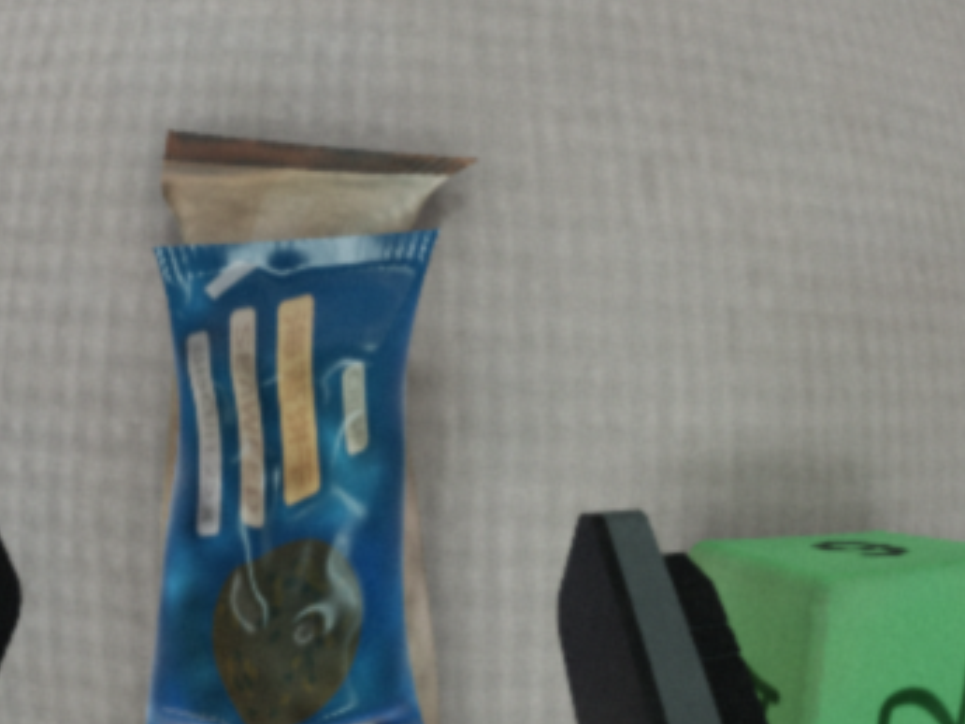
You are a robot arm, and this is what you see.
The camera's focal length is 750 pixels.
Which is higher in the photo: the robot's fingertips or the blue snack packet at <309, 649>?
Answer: The robot's fingertips are higher in the photo.
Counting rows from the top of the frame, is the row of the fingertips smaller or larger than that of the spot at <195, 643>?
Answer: The row number is smaller for the fingertips.
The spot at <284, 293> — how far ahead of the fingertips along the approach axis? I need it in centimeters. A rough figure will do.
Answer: It's 7 centimeters.
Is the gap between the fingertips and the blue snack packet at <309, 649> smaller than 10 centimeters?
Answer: yes
